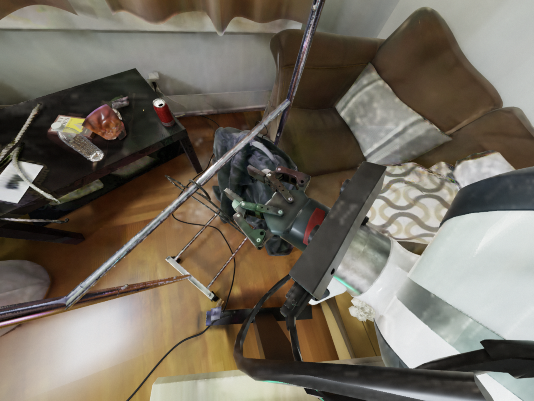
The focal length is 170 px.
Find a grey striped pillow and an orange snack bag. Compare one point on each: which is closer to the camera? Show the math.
Grey striped pillow: pixel (392, 131), depth ≈ 90.3 cm
Orange snack bag: pixel (107, 127), depth ≈ 80.7 cm
Compare the depths: 80.7 < 90.3
Answer: orange snack bag
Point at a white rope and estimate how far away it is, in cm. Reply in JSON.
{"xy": [13, 156], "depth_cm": 72.3}
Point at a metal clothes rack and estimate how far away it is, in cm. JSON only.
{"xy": [21, 310], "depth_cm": 22.1}
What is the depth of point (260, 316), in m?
0.897
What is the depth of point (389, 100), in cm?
93.7
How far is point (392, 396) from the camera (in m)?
0.031
